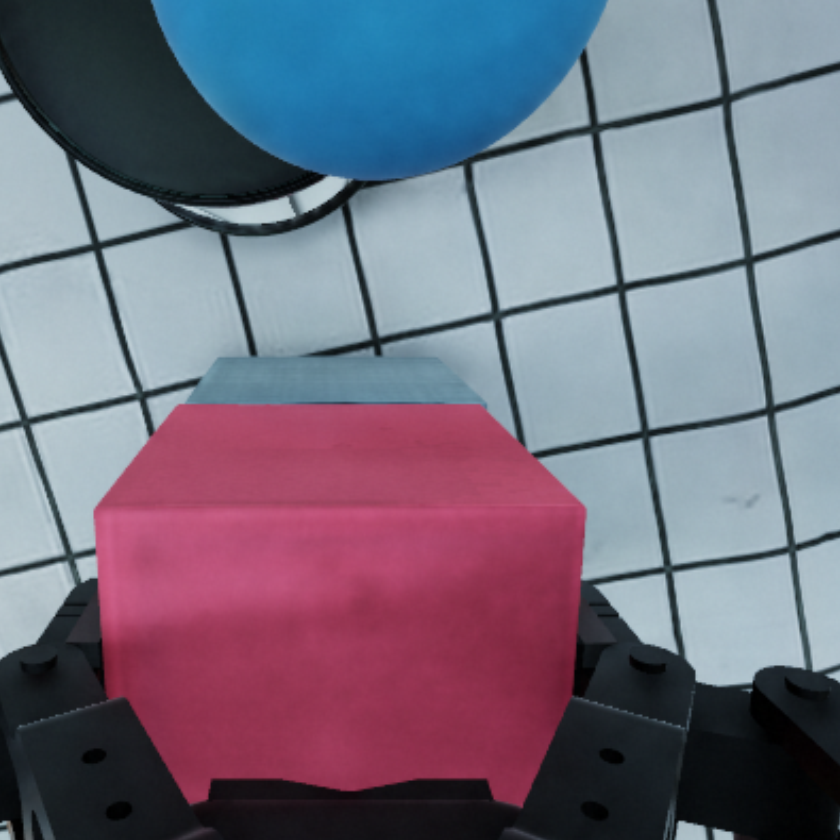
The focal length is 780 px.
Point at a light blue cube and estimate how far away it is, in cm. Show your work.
Pixel: (328, 379)
Edges: (202, 378), (465, 383)
Size in pixels = √((465 - 202)² + (383 - 378)²) = 263 px
Physical size ≈ 7.0 cm
Depth = focal length · physical size / size in pixels = 780 · 7.0 / 263 = 20.8 cm
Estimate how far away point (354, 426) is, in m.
0.157
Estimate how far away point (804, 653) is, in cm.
26.1
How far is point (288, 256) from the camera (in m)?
0.239
